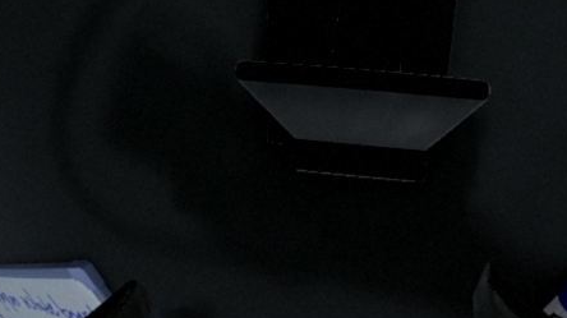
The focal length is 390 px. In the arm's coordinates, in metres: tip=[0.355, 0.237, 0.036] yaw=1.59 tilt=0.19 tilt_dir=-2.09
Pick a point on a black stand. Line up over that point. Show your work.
Black stand: pixel (337, 83)
Where the gripper would land: (339, 174)
Gap right in the image ≈ 0.004 m
Gap up in the image ≈ 0.058 m
Image right, in the arm's axes = (cos(yaw), sin(yaw)) = (cos(1.59), sin(1.59)) = (-0.019, 1.000)
Image up, in the arm's axes = (-sin(yaw), cos(yaw)) = (-1.000, -0.019)
Move = gap right × image right + gap up × image up = 0.004 × (-0.019, 1.000) + 0.058 × (-1.000, -0.019) = (-0.058, 0.003) m
New position = tip + move = (0.355, 0.237) + (-0.058, 0.003) = (0.297, 0.240) m
Distance to move = √((-0.058)² + 0.003²) = 0.058 m
Lined up before the move (within 0.02 m)? 0.058 ≥ 0.02, so no
